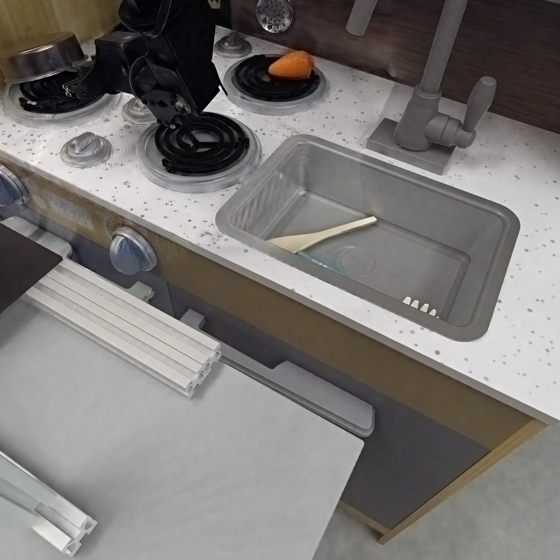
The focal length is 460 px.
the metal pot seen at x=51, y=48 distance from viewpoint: 49.5 centimeters
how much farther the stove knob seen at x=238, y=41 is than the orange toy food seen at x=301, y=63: 9.7 centimeters
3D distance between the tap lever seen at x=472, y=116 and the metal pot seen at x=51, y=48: 45.0 centimeters
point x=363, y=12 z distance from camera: 41.9 centimeters
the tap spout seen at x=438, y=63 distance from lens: 44.1 centimeters
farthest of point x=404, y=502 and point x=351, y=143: point x=404, y=502
